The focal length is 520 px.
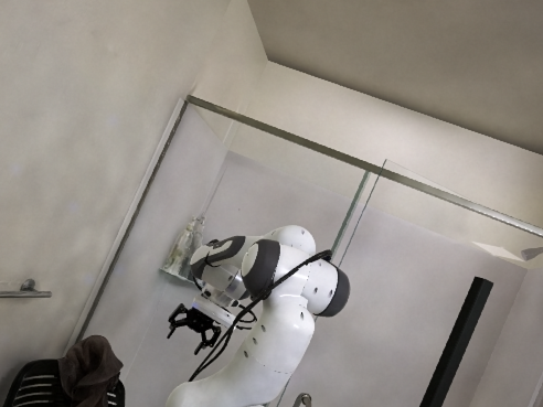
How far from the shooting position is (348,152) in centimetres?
261.3

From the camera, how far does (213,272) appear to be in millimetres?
1304

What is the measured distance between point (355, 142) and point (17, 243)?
1.71m

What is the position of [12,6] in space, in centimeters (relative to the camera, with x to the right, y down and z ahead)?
(-54.7, -41.6, 108.7)

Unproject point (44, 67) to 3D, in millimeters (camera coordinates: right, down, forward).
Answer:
(-549, -327, 1241)

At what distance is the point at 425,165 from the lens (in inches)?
100.17

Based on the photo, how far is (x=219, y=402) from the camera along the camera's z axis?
94.2 centimetres

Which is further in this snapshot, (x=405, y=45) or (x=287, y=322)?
(x=405, y=45)

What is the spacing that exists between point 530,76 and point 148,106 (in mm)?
1332

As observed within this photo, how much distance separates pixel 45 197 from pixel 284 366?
0.89m

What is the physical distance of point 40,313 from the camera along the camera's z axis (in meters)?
1.62

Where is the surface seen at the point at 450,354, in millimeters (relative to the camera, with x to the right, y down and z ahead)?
(318, 270, 925)

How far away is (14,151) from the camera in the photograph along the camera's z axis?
1246 millimetres

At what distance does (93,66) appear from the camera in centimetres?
141.4

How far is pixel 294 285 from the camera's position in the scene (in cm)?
94.5

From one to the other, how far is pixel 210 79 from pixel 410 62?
0.81m

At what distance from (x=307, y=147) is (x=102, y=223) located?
2.571 ft

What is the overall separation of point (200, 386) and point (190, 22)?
4.308 ft

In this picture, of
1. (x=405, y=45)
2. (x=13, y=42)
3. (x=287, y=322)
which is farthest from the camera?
(x=405, y=45)

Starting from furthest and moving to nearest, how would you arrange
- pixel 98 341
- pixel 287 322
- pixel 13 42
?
pixel 98 341, pixel 13 42, pixel 287 322

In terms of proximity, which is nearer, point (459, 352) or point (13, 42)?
point (459, 352)

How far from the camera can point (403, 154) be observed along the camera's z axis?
257.0 centimetres
